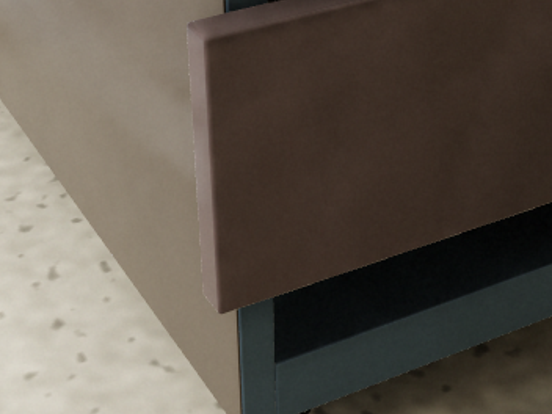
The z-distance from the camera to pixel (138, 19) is 0.574 m.
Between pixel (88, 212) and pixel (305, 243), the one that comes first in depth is pixel (305, 243).
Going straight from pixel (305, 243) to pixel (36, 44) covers 0.314 m.
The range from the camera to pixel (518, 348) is 0.735 m.
